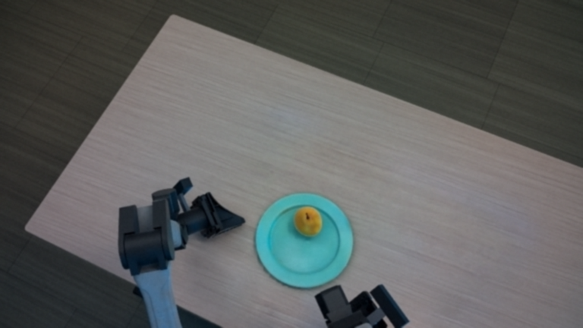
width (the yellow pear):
7cm.
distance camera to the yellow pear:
150cm.
